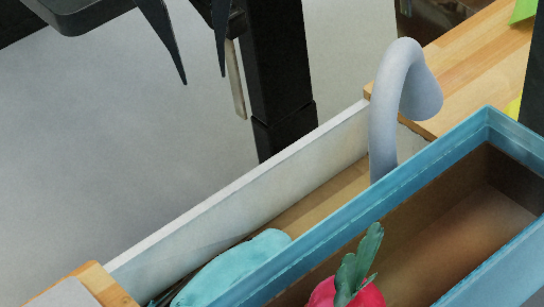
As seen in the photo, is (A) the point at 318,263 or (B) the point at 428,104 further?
(B) the point at 428,104

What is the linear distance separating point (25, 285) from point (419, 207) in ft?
3.532

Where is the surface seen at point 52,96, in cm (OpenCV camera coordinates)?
(-46.0, -11.9, 190.7)

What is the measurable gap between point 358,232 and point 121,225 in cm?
107.9

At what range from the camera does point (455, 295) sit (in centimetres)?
53.0

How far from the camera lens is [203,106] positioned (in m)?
1.826

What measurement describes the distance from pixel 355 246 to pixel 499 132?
13.8 cm

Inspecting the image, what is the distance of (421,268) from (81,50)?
153.6 centimetres

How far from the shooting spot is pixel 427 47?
0.956 m

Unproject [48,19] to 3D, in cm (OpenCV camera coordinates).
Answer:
(-20.9, -12.5, 85.6)

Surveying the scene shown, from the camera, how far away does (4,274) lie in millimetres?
1558

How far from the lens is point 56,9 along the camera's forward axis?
2.742 ft

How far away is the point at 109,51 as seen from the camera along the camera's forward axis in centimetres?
200.0

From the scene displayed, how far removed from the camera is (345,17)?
199.7 cm

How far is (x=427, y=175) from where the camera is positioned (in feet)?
1.993

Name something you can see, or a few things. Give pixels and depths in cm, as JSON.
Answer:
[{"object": "gray faucet spout", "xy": [414, 85], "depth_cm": 66.1}]

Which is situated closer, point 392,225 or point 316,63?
point 392,225

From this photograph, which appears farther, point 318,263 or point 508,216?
point 508,216
